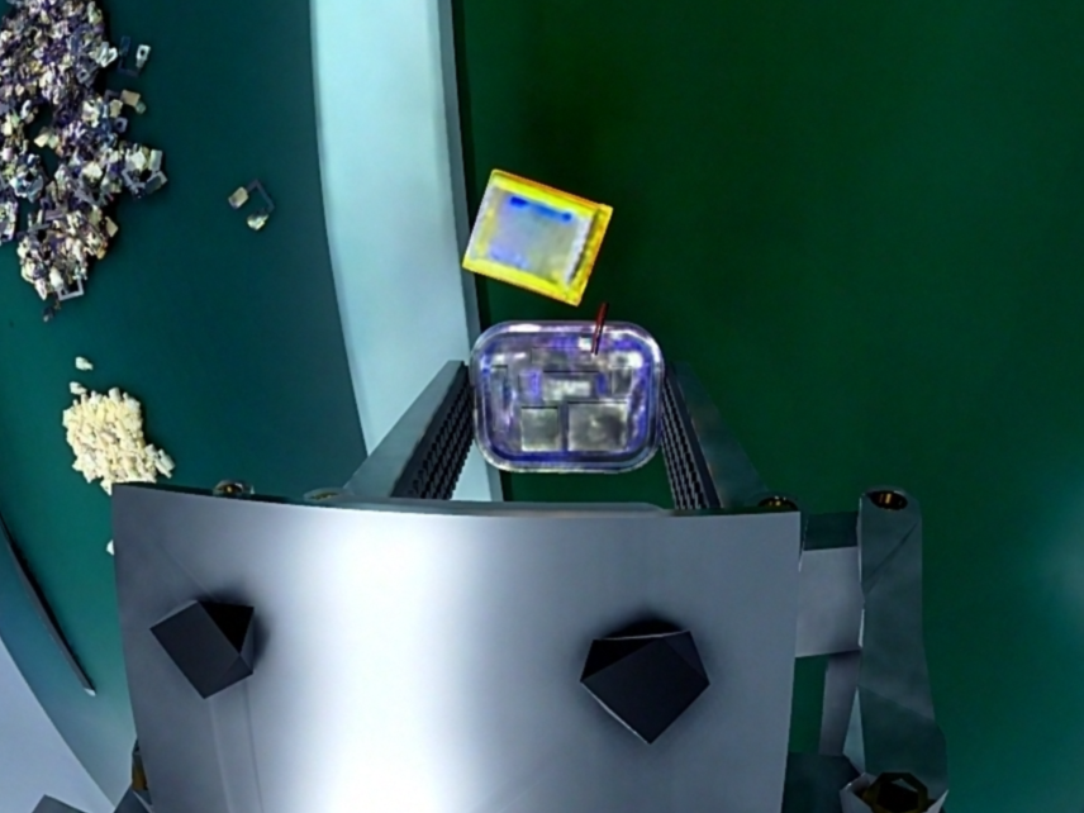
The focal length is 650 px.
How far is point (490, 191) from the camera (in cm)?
15.5
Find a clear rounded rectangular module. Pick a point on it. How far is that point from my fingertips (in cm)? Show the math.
Where the fingertips would meet: pixel (567, 398), depth ≈ 17.6 cm
Clear rounded rectangular module: pixel (579, 402), depth ≈ 16.9 cm
Forward = object depth - fingertip depth = 16.9 - 17.6 = -0.7 cm
Right of the fingertips ≈ 0.3 cm
Down from the fingertips ≈ 0.0 cm
Straight-line distance = √(forward² + right² + down²) = √((-0.7)² + 0.3² + 0.0²) = 0.8 cm
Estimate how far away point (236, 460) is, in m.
0.212
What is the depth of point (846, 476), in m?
0.235
